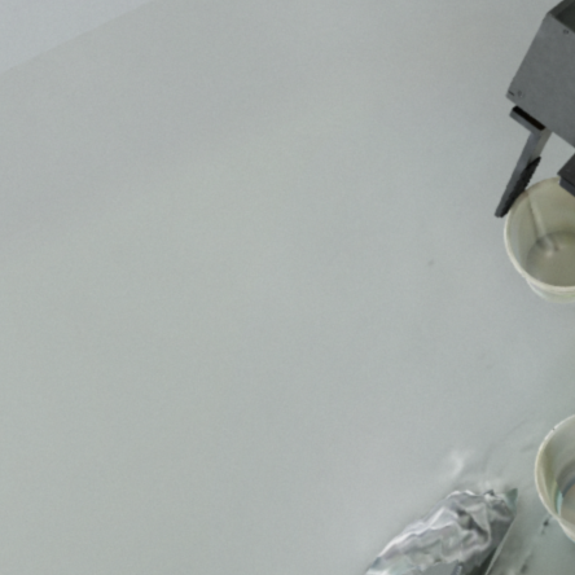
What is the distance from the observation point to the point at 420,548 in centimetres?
271.7

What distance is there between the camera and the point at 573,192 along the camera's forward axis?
8.315ft

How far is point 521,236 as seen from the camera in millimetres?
2665

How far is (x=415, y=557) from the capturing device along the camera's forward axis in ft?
8.904

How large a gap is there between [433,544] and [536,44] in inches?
16.30

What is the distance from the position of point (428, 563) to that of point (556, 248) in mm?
255

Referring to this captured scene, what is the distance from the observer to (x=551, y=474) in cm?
266.5

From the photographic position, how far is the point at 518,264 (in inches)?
102.89

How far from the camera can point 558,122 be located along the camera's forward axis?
8.359 ft

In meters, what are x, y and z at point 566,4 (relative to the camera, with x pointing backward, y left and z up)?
(-2.524, -0.196, 0.199)

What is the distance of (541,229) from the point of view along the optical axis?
269.2 centimetres

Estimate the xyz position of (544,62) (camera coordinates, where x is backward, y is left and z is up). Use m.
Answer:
(-2.531, -0.181, 0.158)
